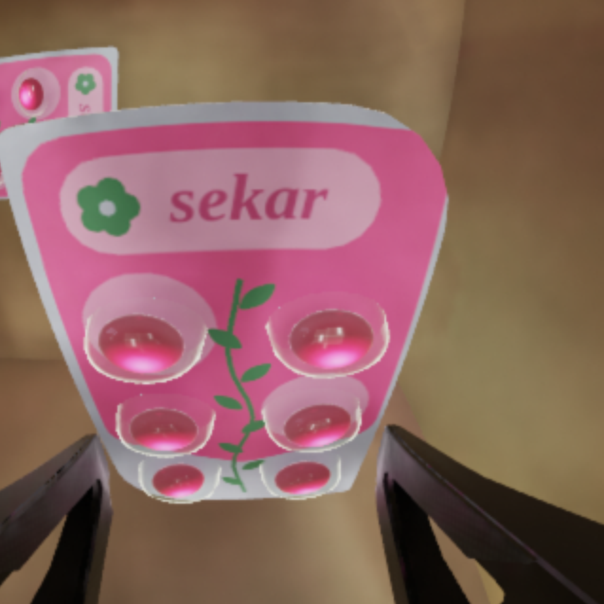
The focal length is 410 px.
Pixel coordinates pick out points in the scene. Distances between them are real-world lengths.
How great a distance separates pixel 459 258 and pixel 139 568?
7.98 inches

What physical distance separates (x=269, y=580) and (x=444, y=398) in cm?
12.5

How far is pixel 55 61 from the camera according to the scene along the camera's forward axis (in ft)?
0.445

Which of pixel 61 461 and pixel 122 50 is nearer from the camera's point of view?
pixel 61 461

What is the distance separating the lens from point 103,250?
61mm

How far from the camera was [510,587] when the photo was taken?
0.146 ft

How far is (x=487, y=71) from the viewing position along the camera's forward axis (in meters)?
0.161

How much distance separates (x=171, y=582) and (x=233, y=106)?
0.154 meters

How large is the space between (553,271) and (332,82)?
129mm

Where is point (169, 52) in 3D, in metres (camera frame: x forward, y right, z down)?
(0.150, -0.055, -0.113)

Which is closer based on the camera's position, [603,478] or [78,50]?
[603,478]

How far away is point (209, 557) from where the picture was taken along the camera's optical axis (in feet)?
0.440

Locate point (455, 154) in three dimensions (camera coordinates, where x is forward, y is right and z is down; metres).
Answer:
(0.196, 0.083, -0.077)

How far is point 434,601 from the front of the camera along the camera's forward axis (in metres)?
0.070

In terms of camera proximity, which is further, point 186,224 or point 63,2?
point 63,2

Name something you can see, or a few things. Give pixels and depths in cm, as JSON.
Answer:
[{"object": "pink capsule blister pack", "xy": [214, 286], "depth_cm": 6.9}]

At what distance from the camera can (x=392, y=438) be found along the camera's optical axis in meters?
0.092

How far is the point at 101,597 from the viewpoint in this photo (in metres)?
0.106
